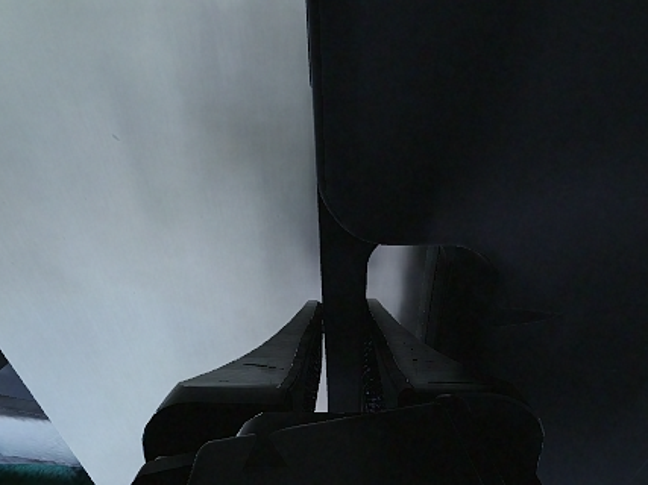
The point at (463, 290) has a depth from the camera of 3.2 inches.
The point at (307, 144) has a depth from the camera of 5.0 inches.
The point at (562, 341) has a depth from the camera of 2.9 inches.
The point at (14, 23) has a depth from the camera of 4.7 inches.
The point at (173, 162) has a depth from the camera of 5.4 inches.
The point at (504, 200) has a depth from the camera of 2.3 inches.
